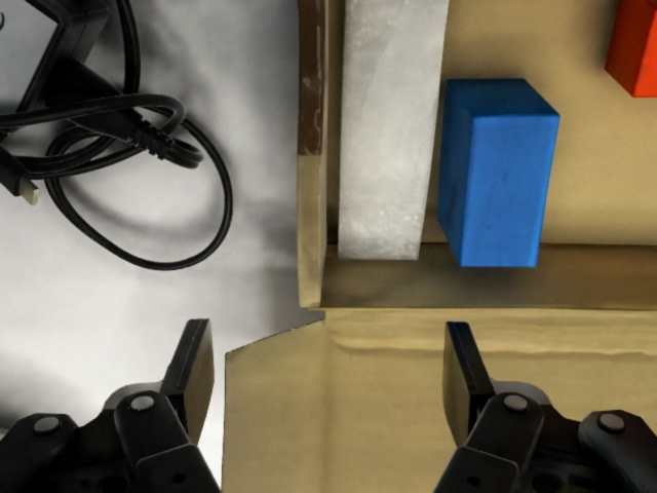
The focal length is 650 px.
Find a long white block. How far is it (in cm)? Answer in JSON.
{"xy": [389, 198], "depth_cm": 25.1}
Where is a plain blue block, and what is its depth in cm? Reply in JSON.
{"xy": [477, 198], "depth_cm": 23.0}
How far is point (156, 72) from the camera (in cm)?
24.3
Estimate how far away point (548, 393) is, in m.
0.246
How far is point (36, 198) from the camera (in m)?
0.223
